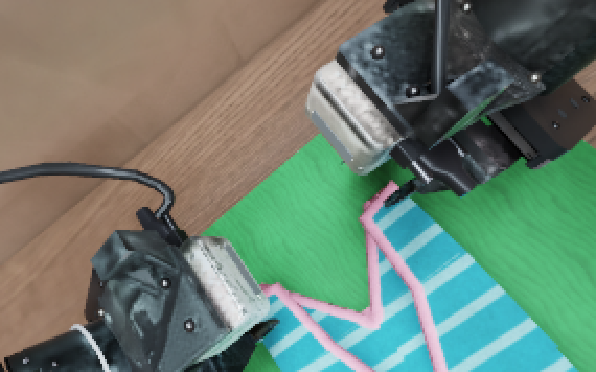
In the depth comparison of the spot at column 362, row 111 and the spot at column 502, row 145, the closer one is the spot at column 362, row 111.
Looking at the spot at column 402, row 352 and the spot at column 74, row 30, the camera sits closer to the spot at column 402, row 352.
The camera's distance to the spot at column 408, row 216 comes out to 301 millimeters.
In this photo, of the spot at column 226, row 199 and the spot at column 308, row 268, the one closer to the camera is the spot at column 308, row 268.
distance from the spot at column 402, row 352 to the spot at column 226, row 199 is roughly 239 millimeters
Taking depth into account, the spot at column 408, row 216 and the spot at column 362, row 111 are 161 millimeters apart.
